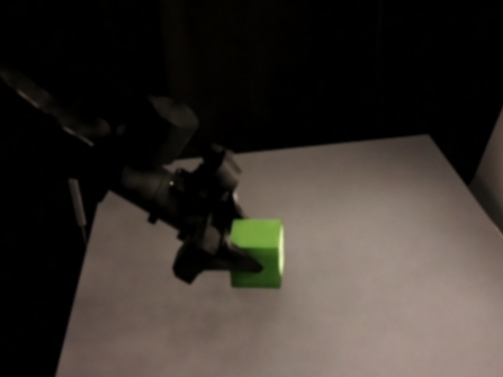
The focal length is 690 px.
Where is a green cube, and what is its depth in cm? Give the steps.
Pixel: (267, 249)
Edge pixels: (255, 287), (257, 219)
Apparent span = sqrt((257 - 255)^2 + (287 - 219)^2) = 68 px
Physical span ≈ 8.4 cm
Distance from the camera = focal length * physical span / apparent span = 690 * 8.4 / 68 = 85.2 cm
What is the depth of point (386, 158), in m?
1.193
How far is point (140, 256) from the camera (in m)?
0.986
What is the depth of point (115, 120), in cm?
81.5
